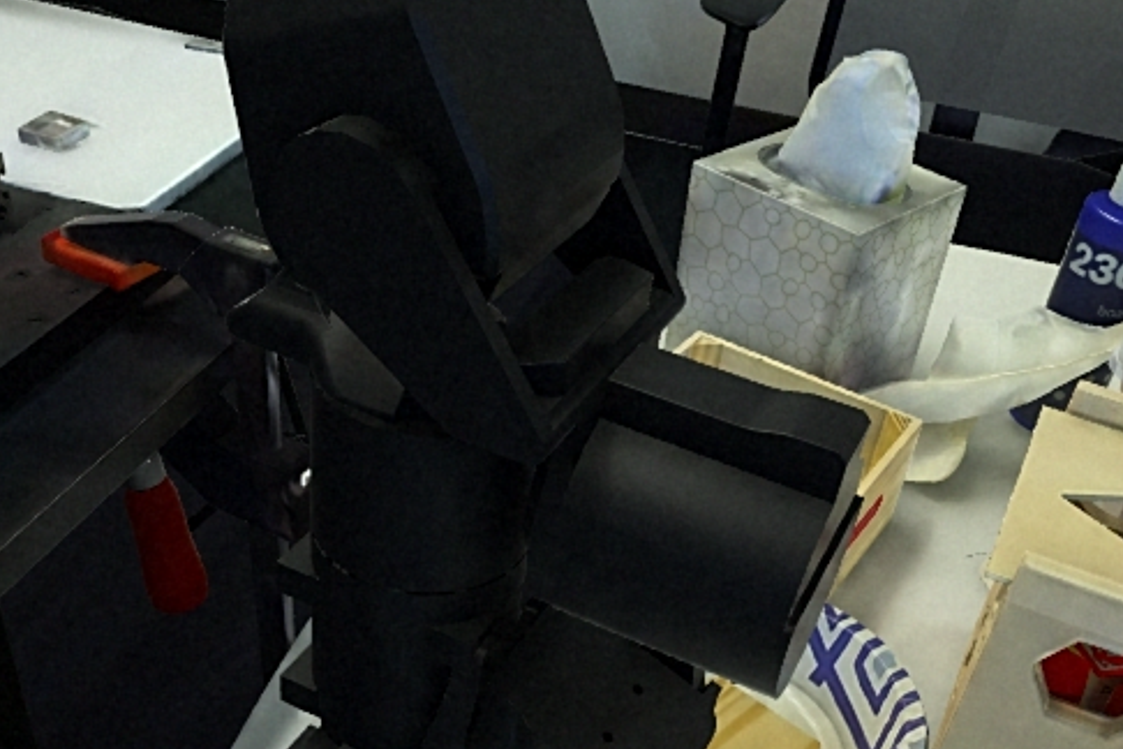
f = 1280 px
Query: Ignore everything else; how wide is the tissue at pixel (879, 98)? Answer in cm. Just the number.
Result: 6.0
